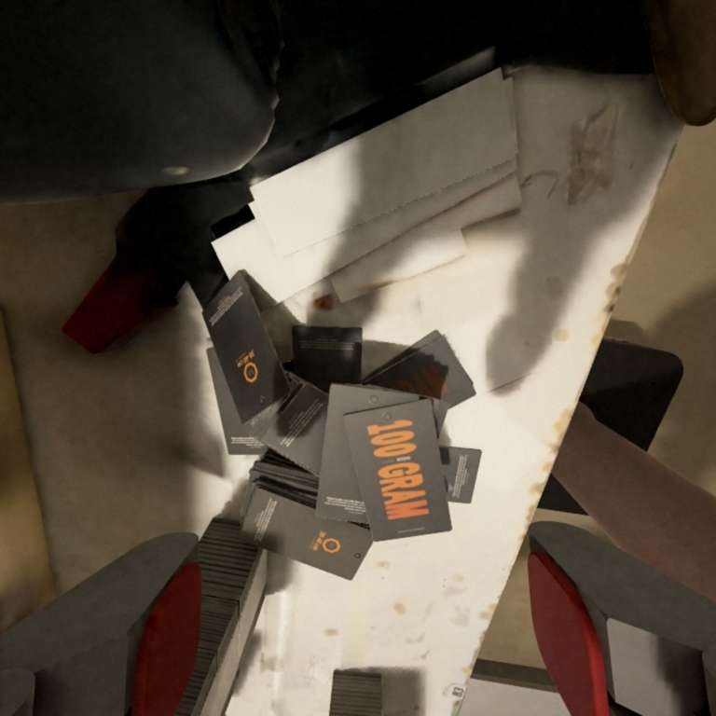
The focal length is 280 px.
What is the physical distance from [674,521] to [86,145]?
0.66 m

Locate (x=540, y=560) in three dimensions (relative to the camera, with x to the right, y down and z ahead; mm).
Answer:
(52, 58, 81)

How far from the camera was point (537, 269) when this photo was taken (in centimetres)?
18.4

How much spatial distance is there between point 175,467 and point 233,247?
0.19 meters

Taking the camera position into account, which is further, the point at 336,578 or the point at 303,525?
the point at 336,578

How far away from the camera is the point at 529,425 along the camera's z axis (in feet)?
0.70

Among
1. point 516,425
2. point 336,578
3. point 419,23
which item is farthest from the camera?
point 336,578

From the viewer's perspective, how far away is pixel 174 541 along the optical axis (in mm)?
93

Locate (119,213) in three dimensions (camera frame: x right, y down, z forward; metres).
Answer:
(-0.163, -0.099, 0.194)

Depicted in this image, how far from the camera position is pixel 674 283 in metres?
0.85

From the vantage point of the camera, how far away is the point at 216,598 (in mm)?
199

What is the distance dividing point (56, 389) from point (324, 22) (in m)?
0.32

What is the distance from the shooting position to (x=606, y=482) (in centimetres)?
48.5

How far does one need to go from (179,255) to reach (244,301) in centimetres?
6.1

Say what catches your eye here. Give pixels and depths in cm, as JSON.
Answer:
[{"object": "white papers", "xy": [357, 226], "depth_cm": 17.8}, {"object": "dark grey card", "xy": [401, 477], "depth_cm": 16.7}]

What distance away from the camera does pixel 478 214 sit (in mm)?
175

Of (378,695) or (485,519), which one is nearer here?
(485,519)

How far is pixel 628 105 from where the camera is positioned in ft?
0.52
